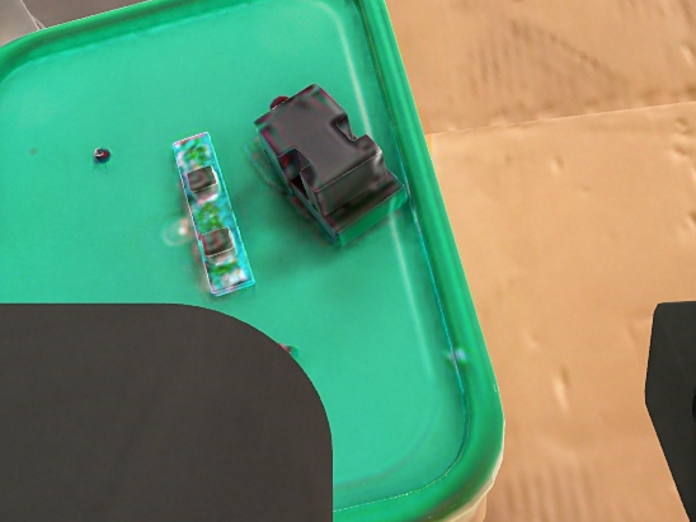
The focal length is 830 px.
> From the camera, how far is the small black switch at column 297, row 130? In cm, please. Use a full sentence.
The small black switch at column 297, row 130 has a depth from the camera of 22.5 centimetres.
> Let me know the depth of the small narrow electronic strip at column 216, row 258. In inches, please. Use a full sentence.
The depth of the small narrow electronic strip at column 216, row 258 is 8.9 inches.
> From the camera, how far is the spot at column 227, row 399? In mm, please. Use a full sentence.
Along the camera's viewing axis, the spot at column 227, row 399 is 24 millimetres out.
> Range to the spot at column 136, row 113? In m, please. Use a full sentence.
Seen from the camera, the spot at column 136, row 113 lies at a depth of 0.264 metres.
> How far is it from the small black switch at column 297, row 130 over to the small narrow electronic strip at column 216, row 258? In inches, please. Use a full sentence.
The estimated distance from the small narrow electronic strip at column 216, row 258 to the small black switch at column 297, row 130 is 1.6 inches.
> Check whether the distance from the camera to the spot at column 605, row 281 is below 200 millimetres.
No
